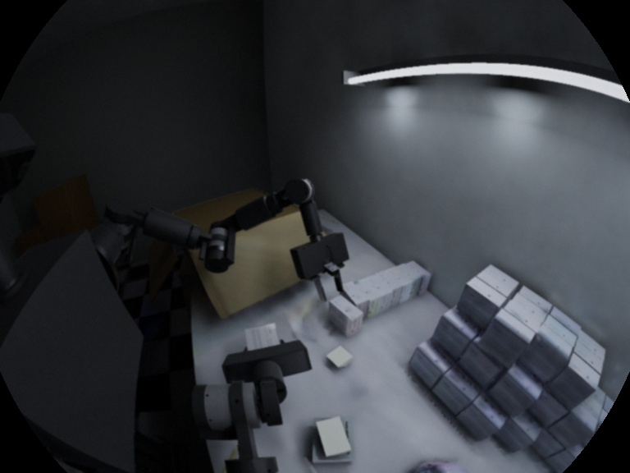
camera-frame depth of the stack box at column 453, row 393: 386 millimeters.
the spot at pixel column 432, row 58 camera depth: 481 millimeters.
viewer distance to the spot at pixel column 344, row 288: 707 millimeters.
